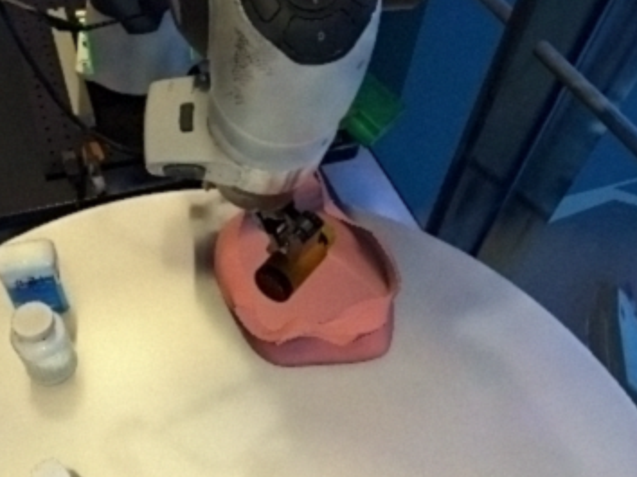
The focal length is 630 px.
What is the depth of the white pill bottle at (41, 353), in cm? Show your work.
Physical span ≈ 5.1 cm
Endpoints: (21, 361), (71, 342)
Span in pixels = √((71 - 21)² + (361 - 342)²) = 53 px
Distance = focal length · physical span / span in pixels = 630 · 5.1 / 53 = 60.6 cm
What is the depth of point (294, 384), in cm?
67.3
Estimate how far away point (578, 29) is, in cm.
133.6
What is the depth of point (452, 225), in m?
1.785
